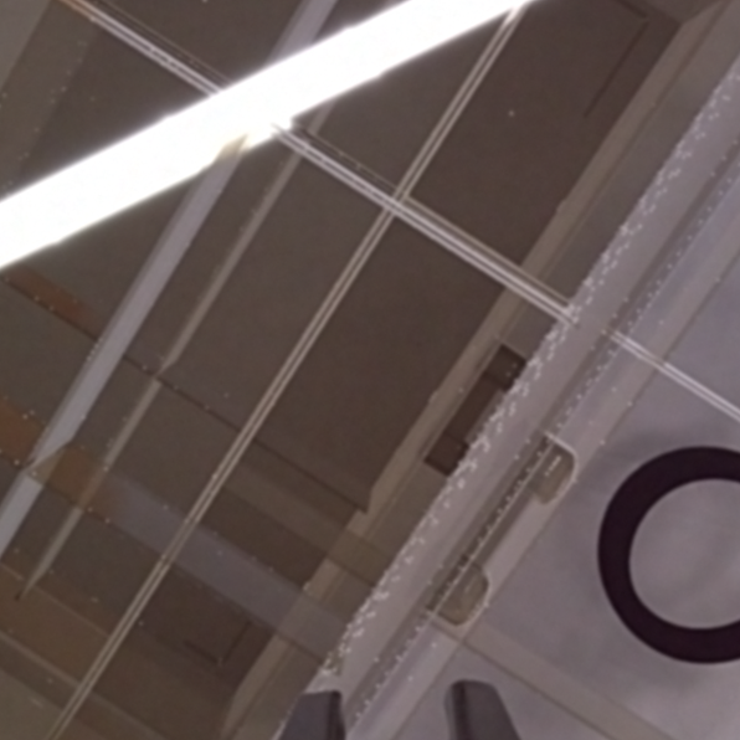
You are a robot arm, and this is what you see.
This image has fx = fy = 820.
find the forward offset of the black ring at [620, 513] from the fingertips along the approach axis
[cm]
7.5 cm
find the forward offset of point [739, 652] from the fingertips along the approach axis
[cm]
6.4 cm
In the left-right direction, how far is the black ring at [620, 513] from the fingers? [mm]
right: 50 mm
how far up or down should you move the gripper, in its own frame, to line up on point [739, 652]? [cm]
down: 6.1 cm
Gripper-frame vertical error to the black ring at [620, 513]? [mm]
down: 33 mm
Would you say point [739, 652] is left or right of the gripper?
right
